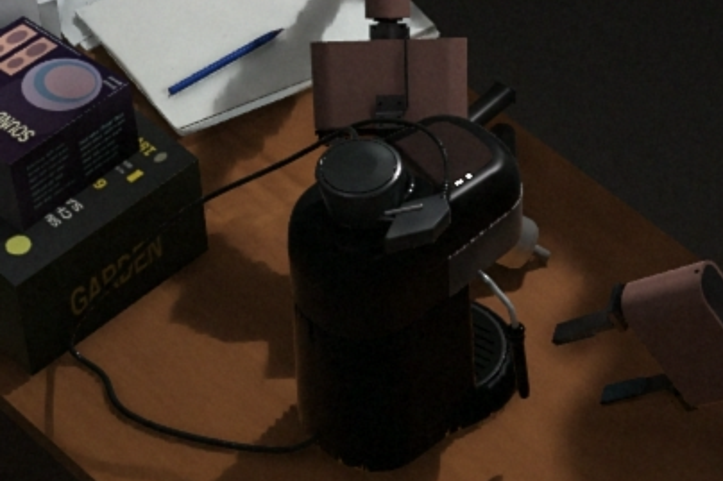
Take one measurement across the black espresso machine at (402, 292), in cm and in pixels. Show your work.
Real span ≈ 18.8 cm
Endpoints: (291, 297), (500, 289)
Span in pixels = √((500 - 291)² + (297 - 289)²) = 209 px
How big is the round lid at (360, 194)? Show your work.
Real span ≈ 8.2 cm
Endpoints: (360, 137), (360, 228)
Span in pixels = 228 - 137 = 91 px
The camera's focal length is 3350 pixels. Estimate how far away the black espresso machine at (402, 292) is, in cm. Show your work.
Depth = focal length · real span / span in pixels = 3350 · 18.8 / 209 = 301.3 cm
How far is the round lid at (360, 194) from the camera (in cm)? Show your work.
Depth = focal length · real span / span in pixels = 3350 · 8.2 / 91 = 301.9 cm
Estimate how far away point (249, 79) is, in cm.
343.2
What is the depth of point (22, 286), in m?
3.098
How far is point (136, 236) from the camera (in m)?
3.190
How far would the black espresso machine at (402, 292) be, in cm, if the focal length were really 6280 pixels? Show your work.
Depth = focal length · real span / span in pixels = 6280 · 18.8 / 209 = 564.9 cm
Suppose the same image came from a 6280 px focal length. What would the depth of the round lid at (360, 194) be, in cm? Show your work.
Depth = focal length · real span / span in pixels = 6280 · 8.2 / 91 = 565.9 cm
